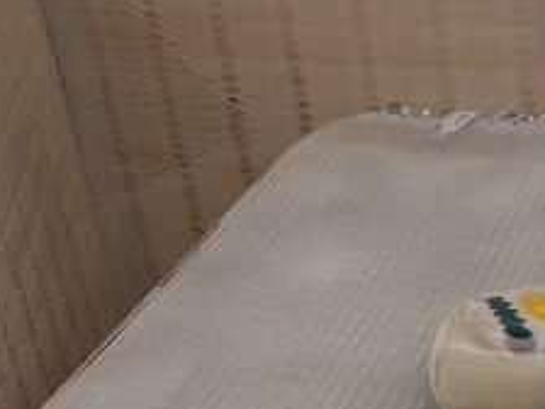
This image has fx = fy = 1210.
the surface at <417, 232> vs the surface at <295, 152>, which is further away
The surface at <295, 152> is further away.
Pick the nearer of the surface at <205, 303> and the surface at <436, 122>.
That's the surface at <205, 303>.
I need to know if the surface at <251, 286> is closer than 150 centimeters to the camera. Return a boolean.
True
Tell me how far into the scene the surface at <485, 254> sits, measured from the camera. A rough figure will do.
73 centimeters, roughly.
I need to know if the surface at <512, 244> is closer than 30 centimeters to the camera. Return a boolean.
False
